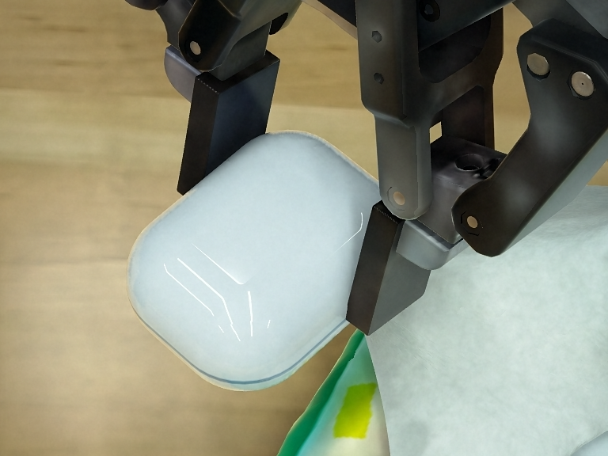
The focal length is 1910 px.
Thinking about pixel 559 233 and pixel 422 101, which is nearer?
pixel 422 101

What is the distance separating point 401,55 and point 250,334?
7.8cm

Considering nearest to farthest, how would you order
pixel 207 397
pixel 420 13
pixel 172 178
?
pixel 420 13 < pixel 207 397 < pixel 172 178

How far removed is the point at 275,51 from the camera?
0.614 meters

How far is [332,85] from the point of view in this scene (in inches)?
23.89

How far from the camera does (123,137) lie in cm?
59.5

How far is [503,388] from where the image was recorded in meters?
0.482

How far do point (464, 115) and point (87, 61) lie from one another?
231 millimetres

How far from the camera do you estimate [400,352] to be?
0.489 meters

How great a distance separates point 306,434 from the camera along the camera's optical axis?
19.62 inches

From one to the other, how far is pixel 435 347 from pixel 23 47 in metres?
0.198

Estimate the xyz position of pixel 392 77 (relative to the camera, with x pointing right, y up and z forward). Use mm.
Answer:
(17, 30, 377)

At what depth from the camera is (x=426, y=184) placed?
394mm

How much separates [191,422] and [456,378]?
9.5cm

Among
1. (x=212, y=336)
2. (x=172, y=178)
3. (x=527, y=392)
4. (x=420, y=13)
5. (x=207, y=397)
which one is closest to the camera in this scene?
(x=420, y=13)

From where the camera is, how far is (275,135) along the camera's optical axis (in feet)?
1.455

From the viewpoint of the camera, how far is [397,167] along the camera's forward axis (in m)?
0.393

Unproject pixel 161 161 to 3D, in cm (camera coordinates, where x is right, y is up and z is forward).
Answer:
(-4.4, 2.1, 59.1)

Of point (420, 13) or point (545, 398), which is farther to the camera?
point (545, 398)

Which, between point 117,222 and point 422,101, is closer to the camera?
point 422,101

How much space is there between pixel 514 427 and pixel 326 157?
0.091 metres

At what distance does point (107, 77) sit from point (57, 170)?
3.8cm

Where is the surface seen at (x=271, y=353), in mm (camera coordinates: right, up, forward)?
(-7, -28, 419)
